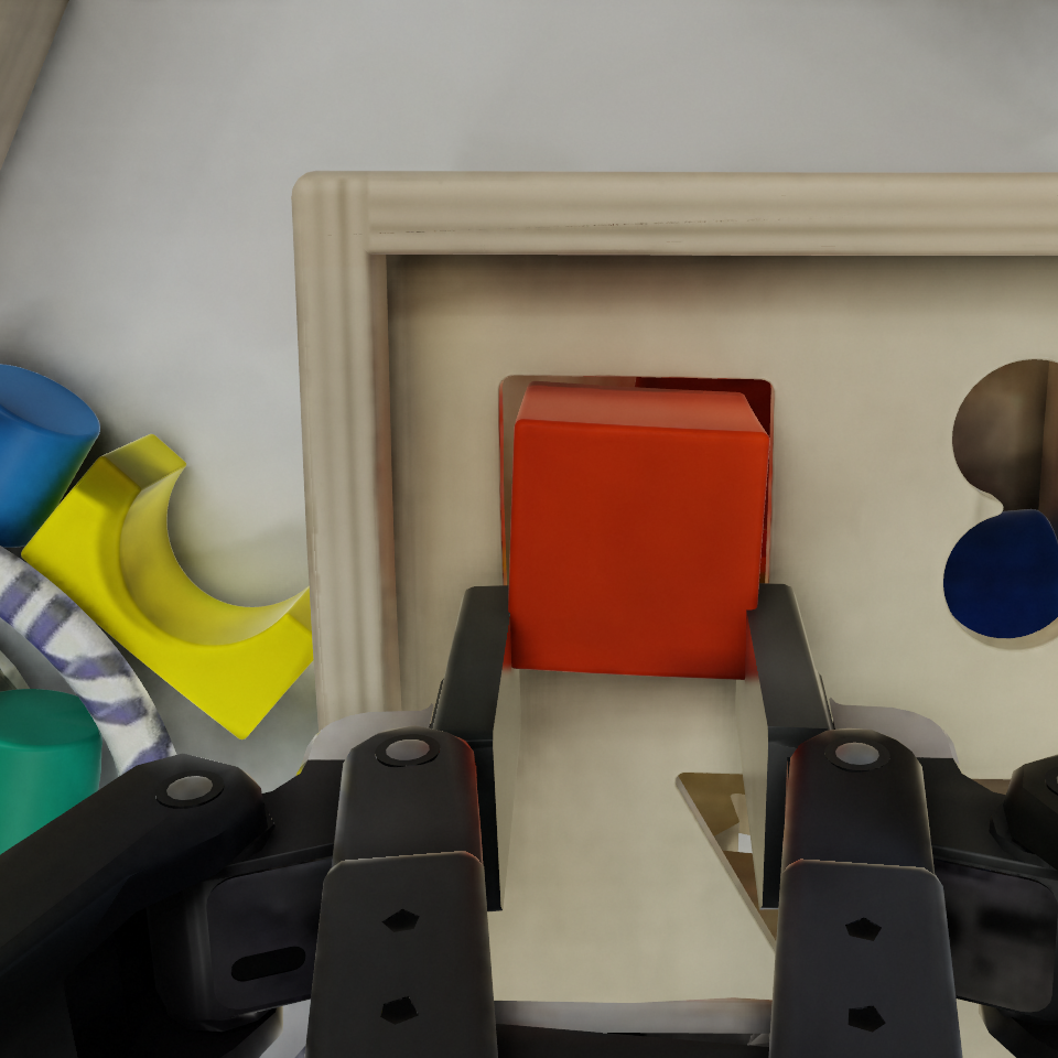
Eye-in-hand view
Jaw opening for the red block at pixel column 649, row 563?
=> Approximately 2.9 cm.
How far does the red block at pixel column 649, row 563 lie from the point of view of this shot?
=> Approximately 15.5 cm.
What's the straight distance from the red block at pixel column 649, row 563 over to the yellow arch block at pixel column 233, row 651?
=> Approximately 16.0 cm.
